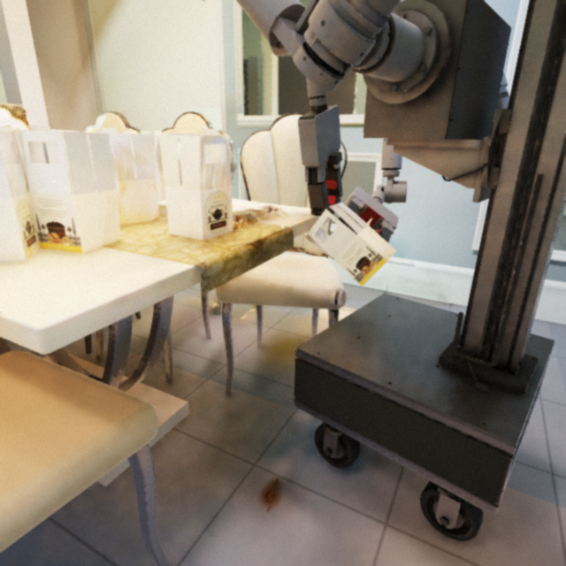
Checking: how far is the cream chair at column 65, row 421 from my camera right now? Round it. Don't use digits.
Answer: Sixty-five centimetres.
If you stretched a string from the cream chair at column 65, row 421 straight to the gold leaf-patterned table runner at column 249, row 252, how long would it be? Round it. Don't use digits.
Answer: Forty-four centimetres.
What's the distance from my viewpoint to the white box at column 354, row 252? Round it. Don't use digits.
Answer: One hundred centimetres.
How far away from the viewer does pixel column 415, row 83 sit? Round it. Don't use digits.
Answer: Seventy centimetres.
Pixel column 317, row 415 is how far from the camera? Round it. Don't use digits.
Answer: One hundred two centimetres.
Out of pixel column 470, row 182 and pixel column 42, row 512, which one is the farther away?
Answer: Pixel column 470, row 182.
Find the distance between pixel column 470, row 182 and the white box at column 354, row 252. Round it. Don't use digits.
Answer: Thirty-one centimetres.
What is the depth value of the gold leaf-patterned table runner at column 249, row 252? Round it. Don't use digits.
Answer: Seventy-eight centimetres.
